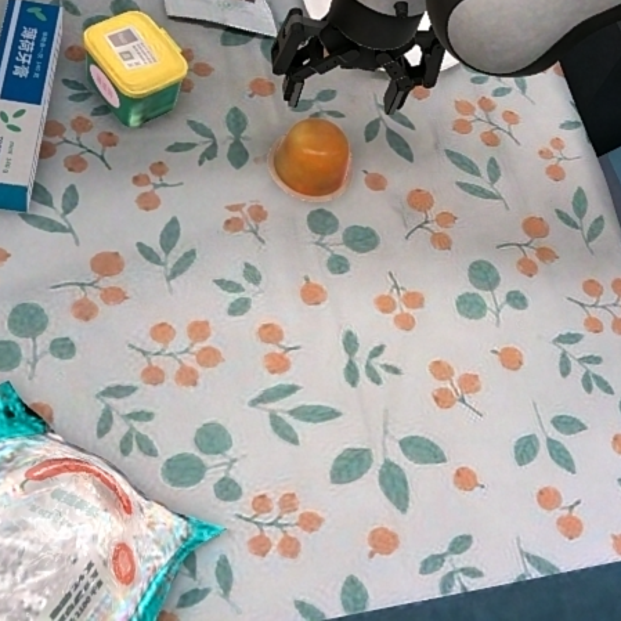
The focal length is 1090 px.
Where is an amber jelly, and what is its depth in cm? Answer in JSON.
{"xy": [324, 152], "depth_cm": 103.1}
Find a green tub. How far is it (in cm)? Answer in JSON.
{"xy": [136, 111], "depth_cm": 102.8}
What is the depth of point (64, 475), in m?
0.82
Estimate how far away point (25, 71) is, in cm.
100.6
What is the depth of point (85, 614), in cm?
78.4
